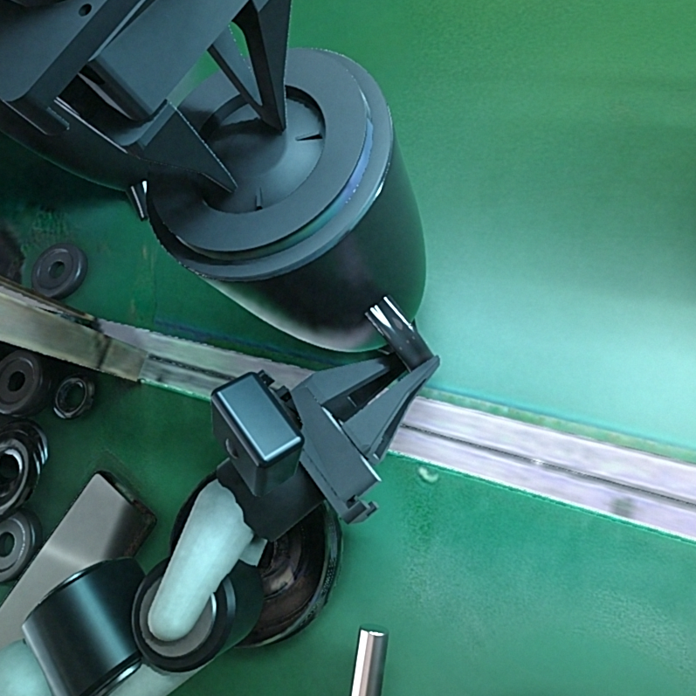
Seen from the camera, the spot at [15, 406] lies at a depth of 47 cm.
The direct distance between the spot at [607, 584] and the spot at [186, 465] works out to 33 cm.
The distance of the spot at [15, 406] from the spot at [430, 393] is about 38 cm.
